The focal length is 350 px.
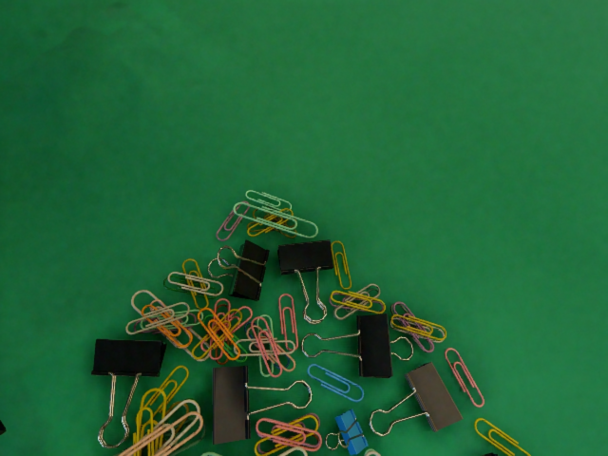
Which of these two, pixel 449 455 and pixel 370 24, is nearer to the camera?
pixel 449 455

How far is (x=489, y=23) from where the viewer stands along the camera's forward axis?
0.309m

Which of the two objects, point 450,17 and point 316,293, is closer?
point 316,293

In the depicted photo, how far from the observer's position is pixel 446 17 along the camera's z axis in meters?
0.306

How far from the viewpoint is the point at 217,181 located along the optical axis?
0.674 ft

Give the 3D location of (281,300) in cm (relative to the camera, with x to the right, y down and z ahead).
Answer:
(-1.1, 3.6, 17.7)

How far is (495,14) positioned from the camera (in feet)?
1.036

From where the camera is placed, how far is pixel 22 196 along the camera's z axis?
0.189 m

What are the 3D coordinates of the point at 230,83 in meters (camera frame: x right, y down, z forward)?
(-0.051, -0.100, 0.243)

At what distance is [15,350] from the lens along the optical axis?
15.5 centimetres

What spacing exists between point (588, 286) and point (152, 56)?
31.0 cm

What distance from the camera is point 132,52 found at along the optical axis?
24.8cm

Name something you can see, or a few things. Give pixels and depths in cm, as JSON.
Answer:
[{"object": "dark grey-brown binder clip", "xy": [441, 413], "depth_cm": 15.4}, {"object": "black binder clip", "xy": [236, 399], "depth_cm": 14.9}, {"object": "blue binder clip", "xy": [349, 421], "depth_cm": 15.0}]

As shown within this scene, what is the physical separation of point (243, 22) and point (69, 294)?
0.229 meters

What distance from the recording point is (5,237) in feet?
0.583

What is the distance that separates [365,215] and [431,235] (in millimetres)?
40

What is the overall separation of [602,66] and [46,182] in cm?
41.8

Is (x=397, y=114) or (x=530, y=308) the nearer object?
(x=530, y=308)
